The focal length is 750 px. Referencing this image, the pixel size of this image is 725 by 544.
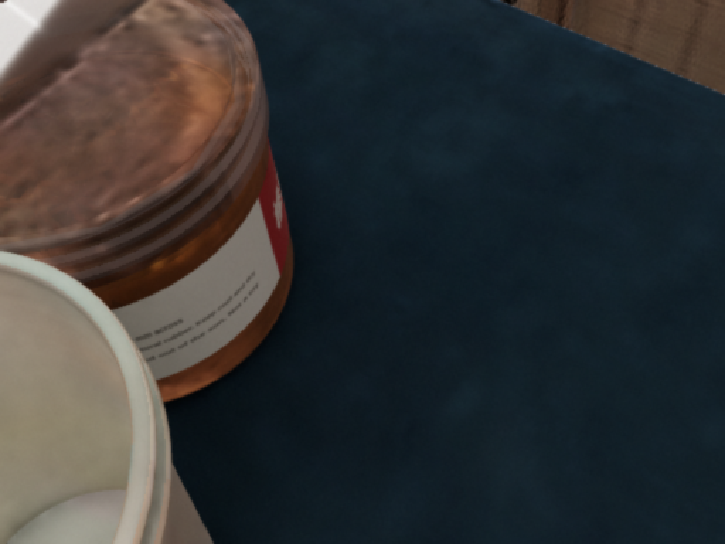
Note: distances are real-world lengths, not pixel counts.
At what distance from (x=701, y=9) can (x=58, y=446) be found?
0.76m

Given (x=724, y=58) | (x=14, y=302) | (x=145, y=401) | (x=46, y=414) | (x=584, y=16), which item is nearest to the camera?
(x=145, y=401)

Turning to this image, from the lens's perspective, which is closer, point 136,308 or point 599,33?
point 136,308

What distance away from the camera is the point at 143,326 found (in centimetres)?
15.8

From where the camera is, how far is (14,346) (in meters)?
0.12

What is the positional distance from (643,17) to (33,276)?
800mm

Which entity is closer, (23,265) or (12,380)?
(23,265)

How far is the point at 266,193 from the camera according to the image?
17.0cm

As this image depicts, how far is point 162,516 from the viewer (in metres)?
0.09

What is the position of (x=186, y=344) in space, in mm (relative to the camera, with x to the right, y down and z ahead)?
(-40, 16, 169)

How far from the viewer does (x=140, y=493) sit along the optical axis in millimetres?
85

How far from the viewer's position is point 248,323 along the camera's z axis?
0.596 ft

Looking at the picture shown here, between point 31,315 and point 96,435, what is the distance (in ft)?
0.13

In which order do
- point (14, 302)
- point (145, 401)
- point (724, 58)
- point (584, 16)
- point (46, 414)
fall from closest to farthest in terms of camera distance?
point (145, 401), point (14, 302), point (46, 414), point (724, 58), point (584, 16)

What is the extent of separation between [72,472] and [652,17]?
775 mm

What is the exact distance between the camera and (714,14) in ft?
2.39

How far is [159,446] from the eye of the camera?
95 mm

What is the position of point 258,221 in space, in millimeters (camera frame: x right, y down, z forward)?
(-23, -11, 168)

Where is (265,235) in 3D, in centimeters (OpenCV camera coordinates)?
(-2.2, -0.8, 17.4)

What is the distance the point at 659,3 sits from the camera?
75.8cm

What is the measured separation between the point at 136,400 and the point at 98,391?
4.0cm

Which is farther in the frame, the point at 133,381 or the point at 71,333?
the point at 71,333
